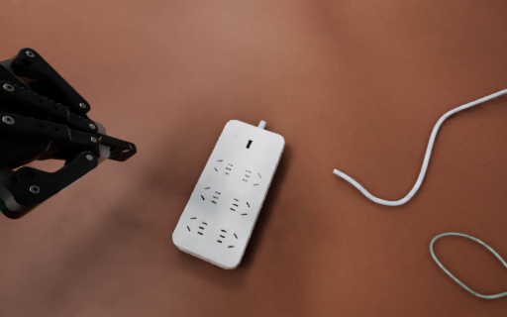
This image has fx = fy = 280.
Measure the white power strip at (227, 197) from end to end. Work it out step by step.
Real span ~ 19.9 cm
Edges: (202, 258), (259, 123)
Span in pixels = sqrt((259 - 202)**2 + (258 - 123)**2) = 147 px
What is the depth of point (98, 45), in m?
0.487
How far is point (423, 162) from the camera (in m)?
0.399
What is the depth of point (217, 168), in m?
0.370
